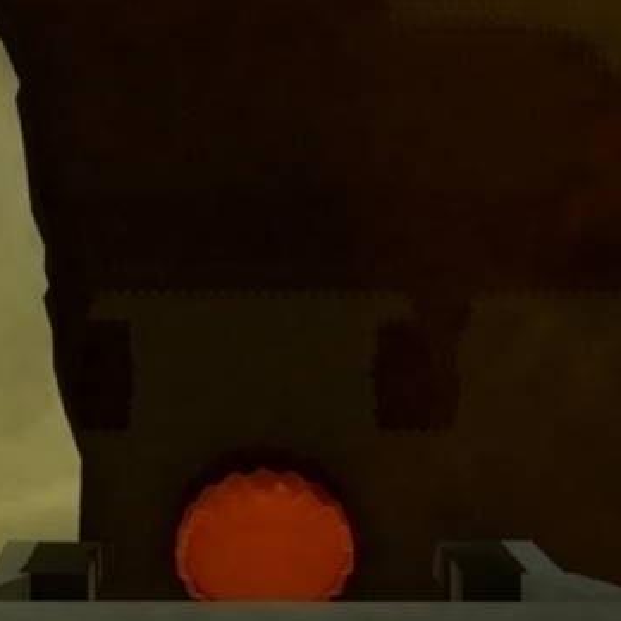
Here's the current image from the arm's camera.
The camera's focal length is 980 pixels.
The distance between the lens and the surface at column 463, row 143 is 15.4cm.
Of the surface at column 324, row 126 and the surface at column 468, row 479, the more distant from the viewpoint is the surface at column 468, row 479.
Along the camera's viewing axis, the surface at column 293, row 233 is 15.8cm out.
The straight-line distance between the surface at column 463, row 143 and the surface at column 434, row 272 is 2.2cm.
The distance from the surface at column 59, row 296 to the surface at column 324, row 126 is 5.2cm.
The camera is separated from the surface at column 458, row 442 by 18.0cm.
